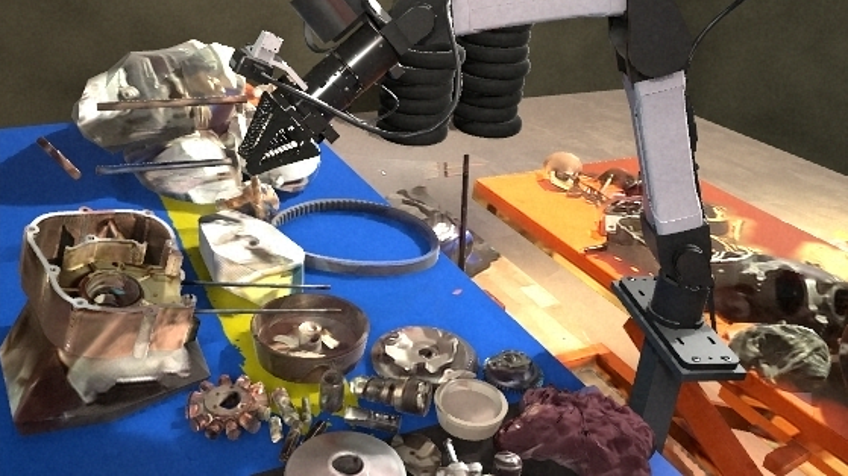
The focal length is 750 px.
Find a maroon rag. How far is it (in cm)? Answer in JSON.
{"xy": [586, 425], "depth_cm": 72.9}
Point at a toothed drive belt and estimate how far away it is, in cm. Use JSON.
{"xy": [404, 264], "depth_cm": 105.5}
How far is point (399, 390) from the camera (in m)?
0.779
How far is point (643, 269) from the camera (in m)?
1.600
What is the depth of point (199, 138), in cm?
127.3
